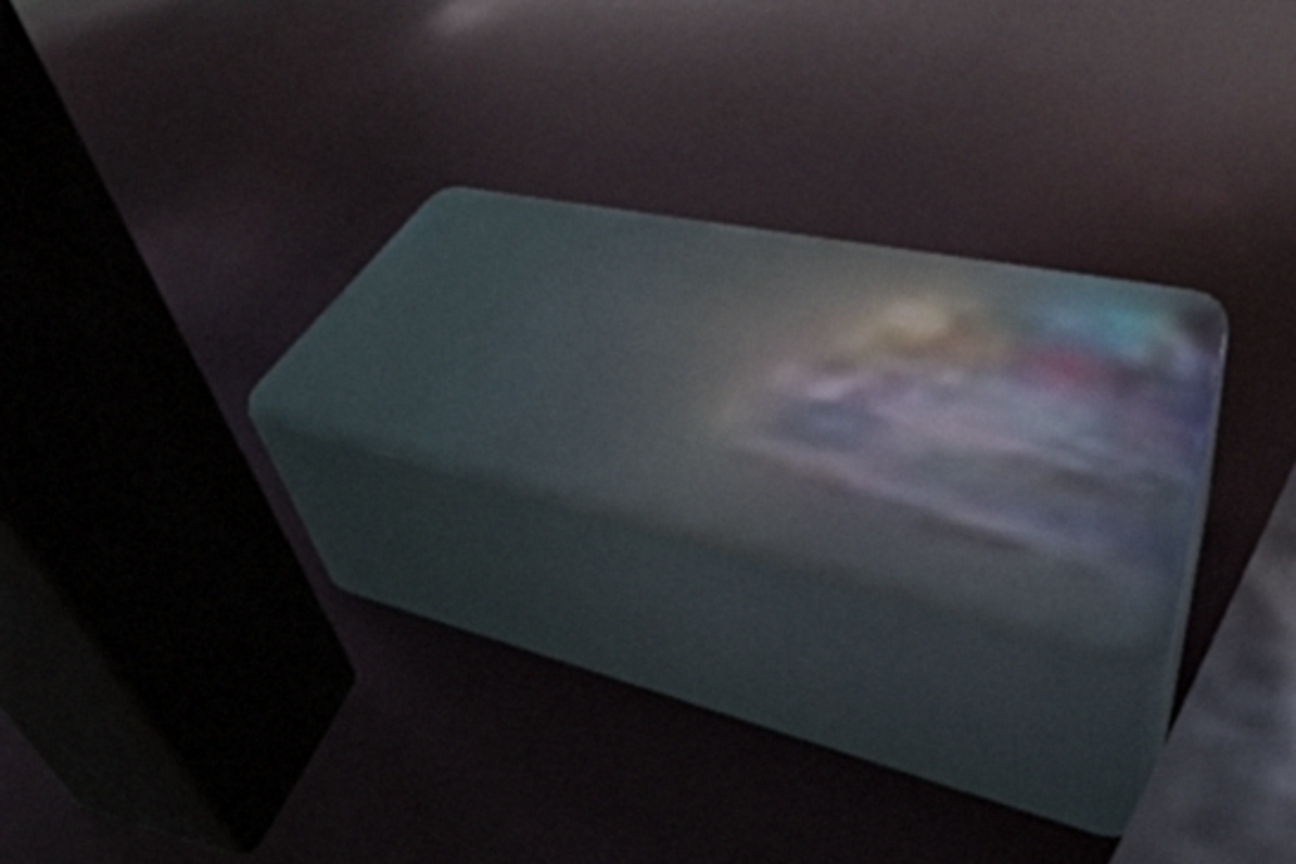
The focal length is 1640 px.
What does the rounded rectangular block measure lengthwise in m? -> 0.182
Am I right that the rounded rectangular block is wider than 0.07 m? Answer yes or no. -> Yes
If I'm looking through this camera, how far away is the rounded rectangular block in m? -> 0.288
